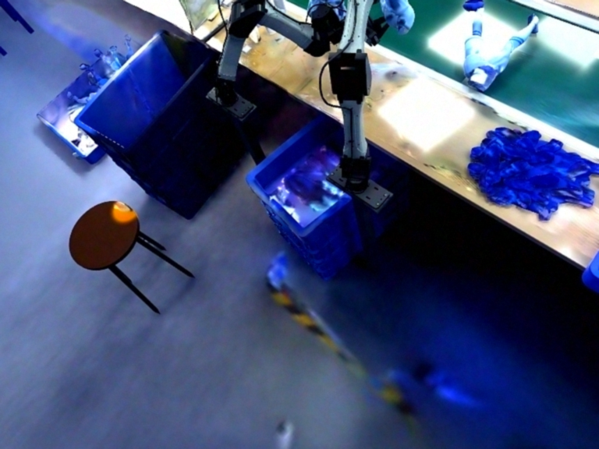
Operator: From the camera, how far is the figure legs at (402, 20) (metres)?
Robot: approx. 1.3 metres
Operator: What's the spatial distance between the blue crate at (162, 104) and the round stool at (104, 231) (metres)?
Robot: approx. 0.8 metres
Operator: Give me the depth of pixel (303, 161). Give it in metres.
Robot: approx. 1.9 metres
